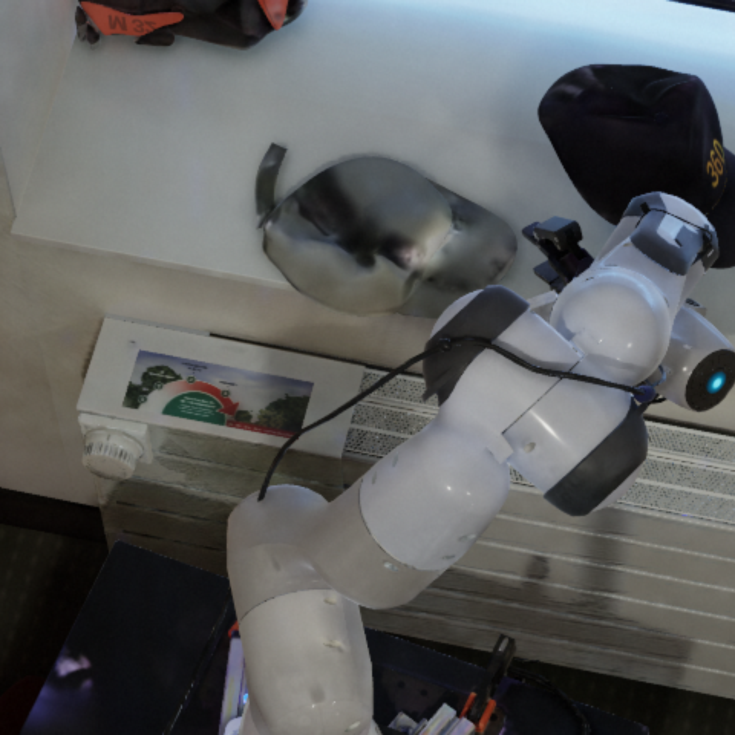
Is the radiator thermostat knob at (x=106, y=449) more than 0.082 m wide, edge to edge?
no
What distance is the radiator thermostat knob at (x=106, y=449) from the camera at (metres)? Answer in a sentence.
The distance from the camera to the radiator thermostat knob at (x=106, y=449) comes out to 3.81 m.
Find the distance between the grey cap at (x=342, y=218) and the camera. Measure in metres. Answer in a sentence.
The distance between the lens and the grey cap at (x=342, y=218) is 3.72 m.
